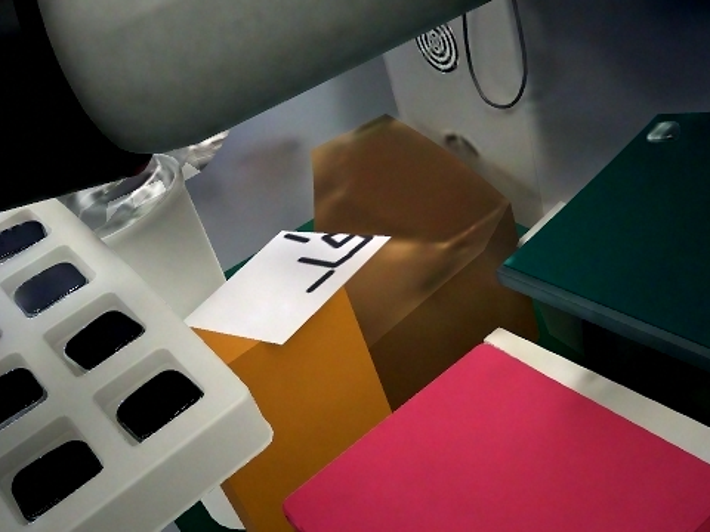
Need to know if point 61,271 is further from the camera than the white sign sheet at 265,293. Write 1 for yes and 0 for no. 0
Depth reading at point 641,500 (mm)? Point 641,500 sits about 751 mm away.
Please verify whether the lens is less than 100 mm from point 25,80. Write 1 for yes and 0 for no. 0
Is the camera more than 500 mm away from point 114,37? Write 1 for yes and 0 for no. 0
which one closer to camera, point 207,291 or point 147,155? Point 147,155, by the look of it.
